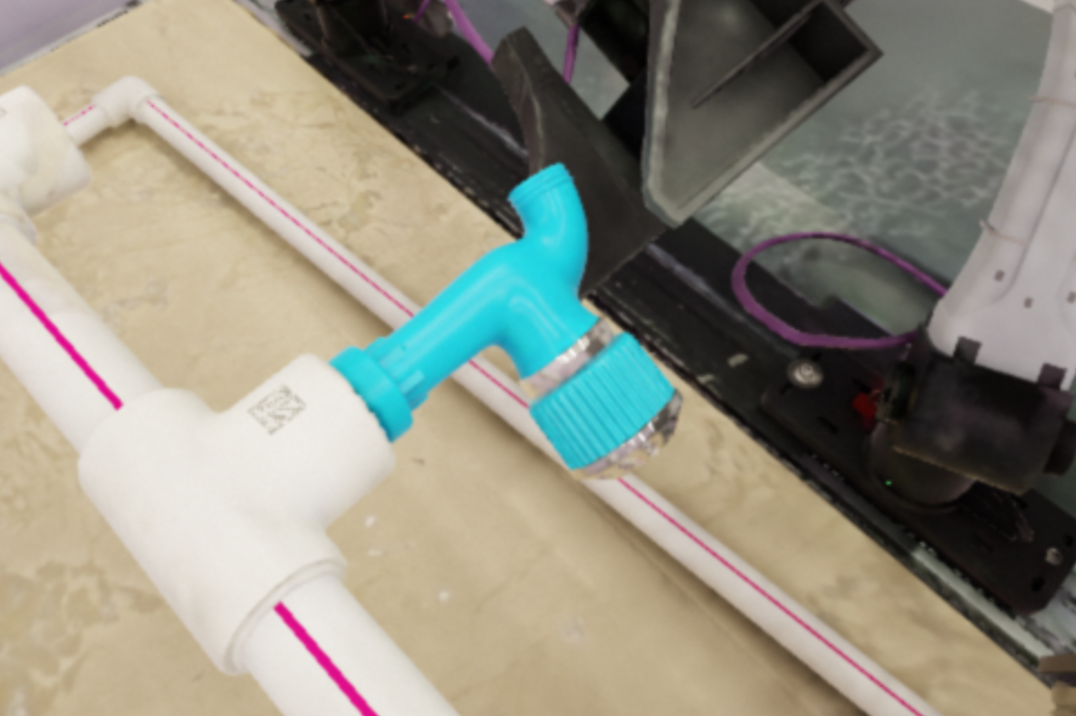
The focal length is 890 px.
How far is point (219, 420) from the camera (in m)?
0.210
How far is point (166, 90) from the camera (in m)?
0.868
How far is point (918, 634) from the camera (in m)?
0.536
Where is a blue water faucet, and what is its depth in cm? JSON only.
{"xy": [588, 427], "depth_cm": 23.8}
